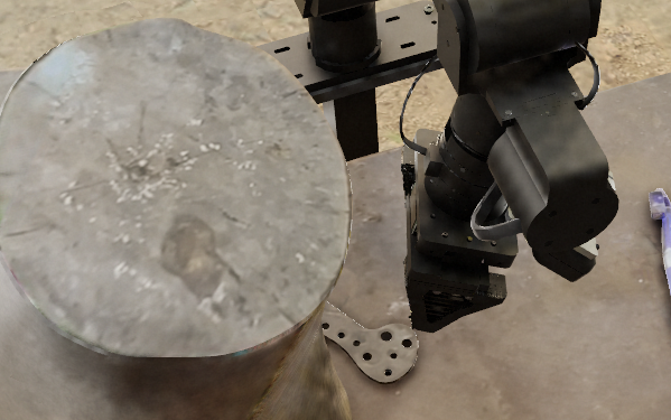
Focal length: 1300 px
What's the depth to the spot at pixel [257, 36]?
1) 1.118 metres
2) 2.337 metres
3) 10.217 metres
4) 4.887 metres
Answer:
2
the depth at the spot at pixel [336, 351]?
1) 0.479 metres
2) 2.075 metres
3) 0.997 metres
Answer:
3
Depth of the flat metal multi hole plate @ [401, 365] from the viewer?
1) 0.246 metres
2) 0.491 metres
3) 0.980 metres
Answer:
3
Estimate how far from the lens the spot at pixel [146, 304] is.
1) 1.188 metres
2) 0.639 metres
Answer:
2
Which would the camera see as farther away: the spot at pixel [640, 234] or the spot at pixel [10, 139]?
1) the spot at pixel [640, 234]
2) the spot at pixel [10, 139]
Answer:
1
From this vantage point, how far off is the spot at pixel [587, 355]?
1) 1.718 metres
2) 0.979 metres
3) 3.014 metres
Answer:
2
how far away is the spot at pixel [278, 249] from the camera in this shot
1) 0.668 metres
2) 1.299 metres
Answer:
1
